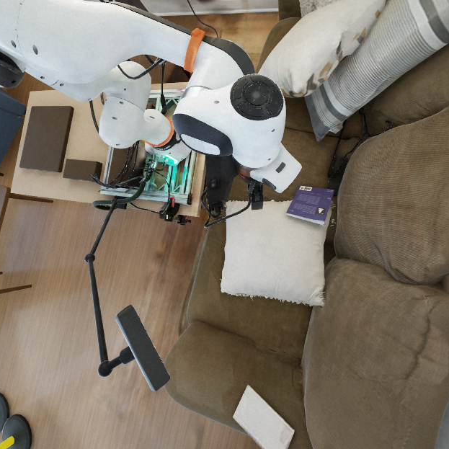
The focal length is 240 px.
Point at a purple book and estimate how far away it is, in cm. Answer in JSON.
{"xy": [305, 203], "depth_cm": 104.2}
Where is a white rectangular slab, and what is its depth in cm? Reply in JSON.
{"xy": [278, 430], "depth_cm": 81.1}
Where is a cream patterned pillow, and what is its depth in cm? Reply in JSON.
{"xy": [288, 63], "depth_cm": 94.6}
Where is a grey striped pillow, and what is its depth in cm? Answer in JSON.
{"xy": [405, 40], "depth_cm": 75.9}
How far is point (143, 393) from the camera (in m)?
1.80
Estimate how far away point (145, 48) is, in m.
0.40
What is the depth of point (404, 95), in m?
0.86
